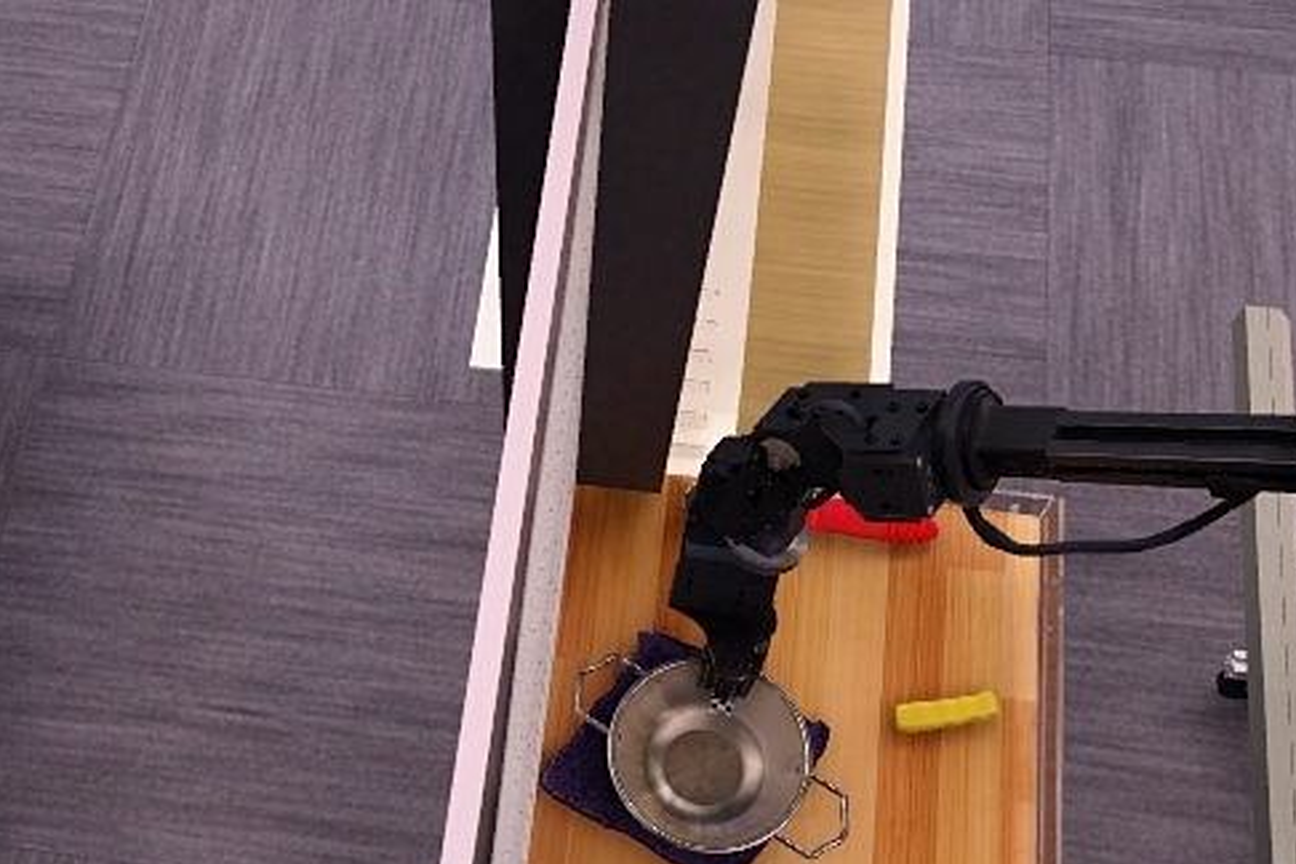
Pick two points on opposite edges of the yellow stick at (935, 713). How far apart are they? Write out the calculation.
Real size ≈ 5.3 cm
Edge pixels: (893, 719), (997, 705)
Size in pixels = √((997 − 893)² + (719 − 705)²) = 105 px
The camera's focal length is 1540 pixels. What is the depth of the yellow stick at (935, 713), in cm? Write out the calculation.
Depth = focal length × real size ÷ size in pixels = 1540 × 5.3 ÷ 105 = 77.7 cm
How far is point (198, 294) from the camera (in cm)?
160.7
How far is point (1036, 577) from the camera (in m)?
0.822
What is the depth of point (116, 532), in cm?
151.2
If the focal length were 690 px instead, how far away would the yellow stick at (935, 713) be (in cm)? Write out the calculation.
Depth = focal length × real size ÷ size in pixels = 690 × 5.3 ÷ 105 = 34.8 cm
